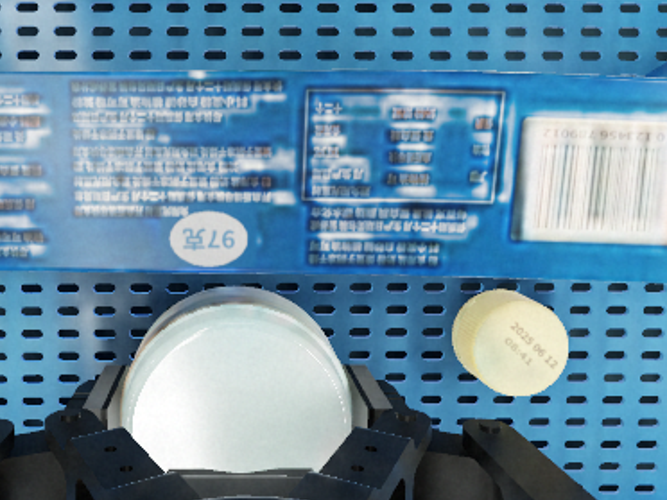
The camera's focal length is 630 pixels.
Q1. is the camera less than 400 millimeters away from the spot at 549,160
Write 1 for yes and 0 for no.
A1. 1

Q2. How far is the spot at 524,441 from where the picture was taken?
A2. 15.6 centimeters

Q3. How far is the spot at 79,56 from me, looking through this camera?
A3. 18.7 centimeters

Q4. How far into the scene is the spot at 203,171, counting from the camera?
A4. 14.9 centimeters

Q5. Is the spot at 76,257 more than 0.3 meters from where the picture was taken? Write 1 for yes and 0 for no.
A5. 0

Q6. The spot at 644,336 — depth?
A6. 23.7 centimeters

